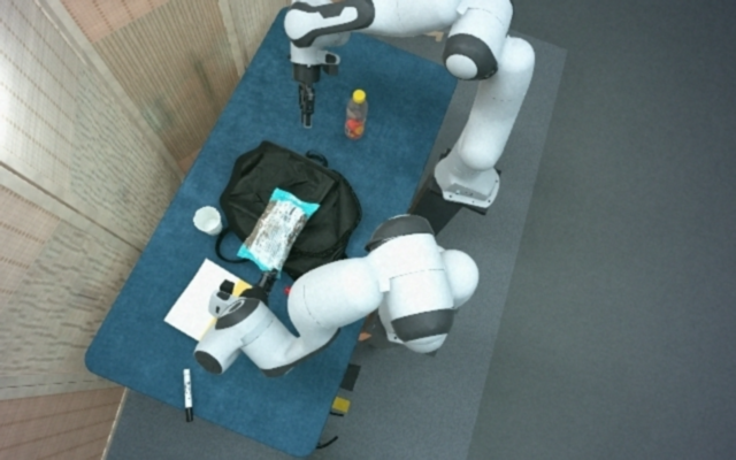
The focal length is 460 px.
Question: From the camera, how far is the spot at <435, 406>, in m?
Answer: 2.04 metres

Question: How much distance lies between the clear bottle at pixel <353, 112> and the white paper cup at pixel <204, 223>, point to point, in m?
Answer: 0.58 metres

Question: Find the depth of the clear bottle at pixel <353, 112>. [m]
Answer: 1.40 metres

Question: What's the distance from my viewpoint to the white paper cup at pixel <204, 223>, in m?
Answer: 1.42 metres

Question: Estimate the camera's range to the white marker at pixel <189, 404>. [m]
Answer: 1.27 metres

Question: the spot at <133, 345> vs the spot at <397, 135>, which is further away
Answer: The spot at <397, 135>

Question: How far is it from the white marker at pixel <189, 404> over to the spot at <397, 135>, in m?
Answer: 1.06 metres

